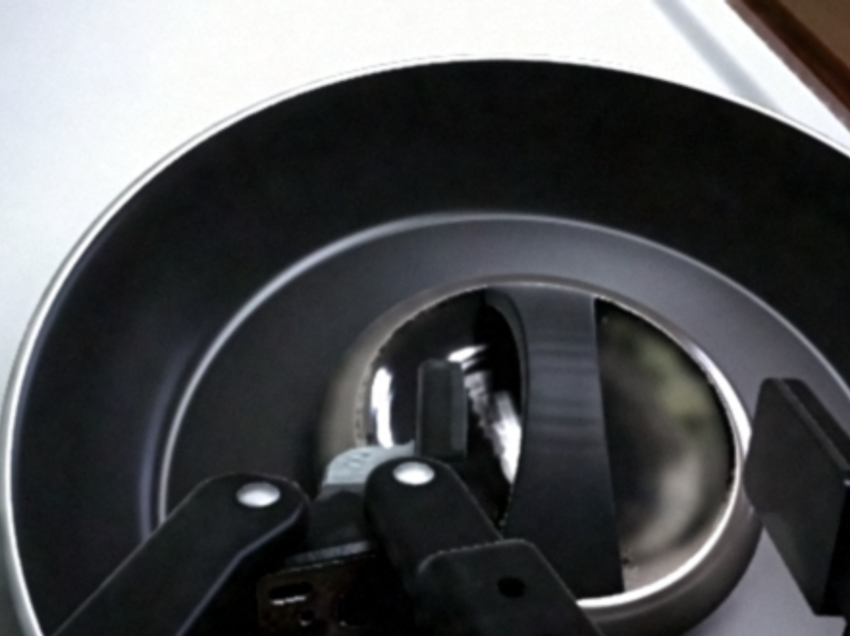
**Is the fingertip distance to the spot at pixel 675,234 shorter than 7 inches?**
yes

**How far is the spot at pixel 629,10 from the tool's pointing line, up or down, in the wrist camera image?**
up by 2.1 inches

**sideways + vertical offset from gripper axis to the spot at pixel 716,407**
right by 1.2 inches; down by 0.6 inches

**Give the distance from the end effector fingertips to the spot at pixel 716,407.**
2.0 inches

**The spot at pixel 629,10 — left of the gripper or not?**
no

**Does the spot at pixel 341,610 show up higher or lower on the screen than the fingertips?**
lower

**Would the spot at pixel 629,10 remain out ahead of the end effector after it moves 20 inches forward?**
no

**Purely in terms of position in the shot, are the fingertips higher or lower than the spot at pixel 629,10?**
lower

